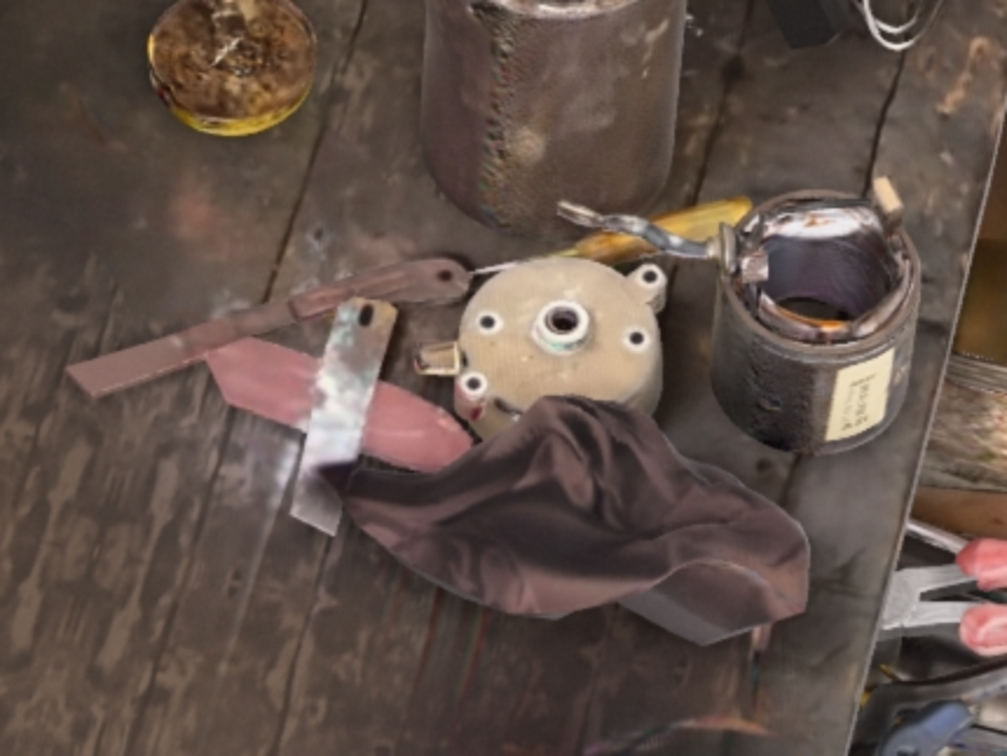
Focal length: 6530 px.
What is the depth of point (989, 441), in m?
2.838
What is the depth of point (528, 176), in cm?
275.7
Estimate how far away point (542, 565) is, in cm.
260.4
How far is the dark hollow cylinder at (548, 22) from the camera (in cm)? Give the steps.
True span: about 10.8 cm
Edge pixels: (426, 12), (683, 34)
Span in pixels = sqrt((683 - 426)^2 + (34 - 12)^2) = 258 px
Distance from the camera = focal length * true span / span in pixels = 6530 * 10.8 / 258 = 273.3 cm
